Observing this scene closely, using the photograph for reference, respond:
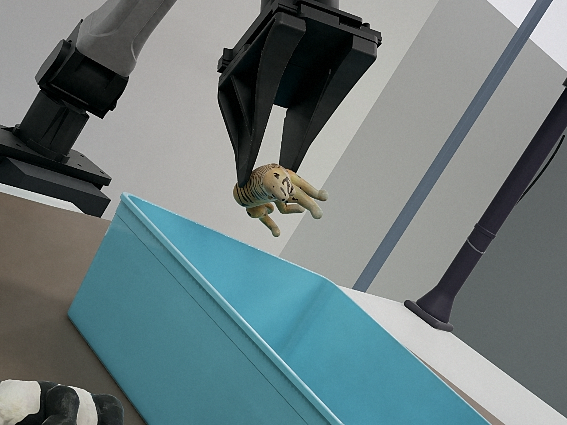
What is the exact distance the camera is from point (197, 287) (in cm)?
79.2

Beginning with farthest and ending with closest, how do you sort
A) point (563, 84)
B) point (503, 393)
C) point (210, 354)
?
point (563, 84) > point (503, 393) > point (210, 354)

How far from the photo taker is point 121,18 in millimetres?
1225

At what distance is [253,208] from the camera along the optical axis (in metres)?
0.842

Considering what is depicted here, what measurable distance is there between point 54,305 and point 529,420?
33.77 inches

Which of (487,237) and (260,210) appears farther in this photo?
(487,237)

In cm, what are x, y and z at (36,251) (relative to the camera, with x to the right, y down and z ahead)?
(-21.0, 3.3, 101.2)

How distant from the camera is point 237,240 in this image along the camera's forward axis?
973 millimetres

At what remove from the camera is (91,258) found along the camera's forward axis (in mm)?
1086

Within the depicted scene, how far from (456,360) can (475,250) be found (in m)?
0.209

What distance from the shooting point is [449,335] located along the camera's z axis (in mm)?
1824

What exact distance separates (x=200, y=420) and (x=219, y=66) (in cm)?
25.9

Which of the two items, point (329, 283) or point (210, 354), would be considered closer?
point (210, 354)

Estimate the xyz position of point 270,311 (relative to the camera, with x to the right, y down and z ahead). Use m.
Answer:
(-0.011, 0.085, 1.023)

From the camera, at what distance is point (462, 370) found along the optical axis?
5.343 ft

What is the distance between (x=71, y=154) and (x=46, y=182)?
129 millimetres

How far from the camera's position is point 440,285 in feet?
5.987
